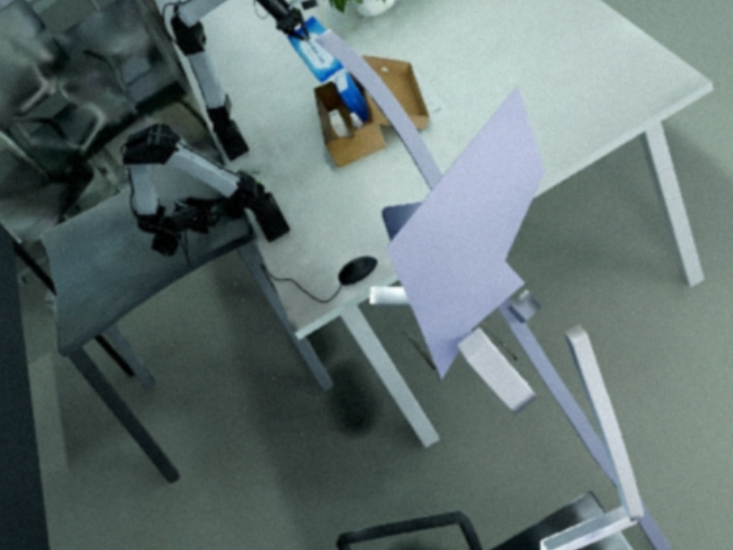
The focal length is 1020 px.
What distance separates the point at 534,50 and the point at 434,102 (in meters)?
0.312

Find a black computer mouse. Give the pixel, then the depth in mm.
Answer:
[362, 270], 2492 mm

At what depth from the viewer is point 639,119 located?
248.8 centimetres

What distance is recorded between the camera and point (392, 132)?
286.7cm

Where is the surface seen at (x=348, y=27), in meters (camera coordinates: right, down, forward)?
(-0.059, -0.815, 3.364)

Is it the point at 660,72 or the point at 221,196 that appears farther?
the point at 221,196

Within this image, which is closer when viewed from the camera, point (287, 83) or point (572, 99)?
point (572, 99)

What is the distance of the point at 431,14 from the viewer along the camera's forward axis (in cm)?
320.6

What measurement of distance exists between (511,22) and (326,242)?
2.973 feet

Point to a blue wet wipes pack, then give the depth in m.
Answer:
[320,57], 2.908 m

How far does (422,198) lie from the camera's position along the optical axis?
2620mm

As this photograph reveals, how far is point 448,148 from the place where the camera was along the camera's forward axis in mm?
2716

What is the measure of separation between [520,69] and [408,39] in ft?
1.574

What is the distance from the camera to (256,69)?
3.422 meters

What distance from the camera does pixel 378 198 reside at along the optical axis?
8.835 feet

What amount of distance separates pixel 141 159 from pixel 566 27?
123.0cm

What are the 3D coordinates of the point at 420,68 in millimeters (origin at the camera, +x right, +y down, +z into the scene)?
(160, -612, 3028)

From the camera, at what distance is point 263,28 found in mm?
3597
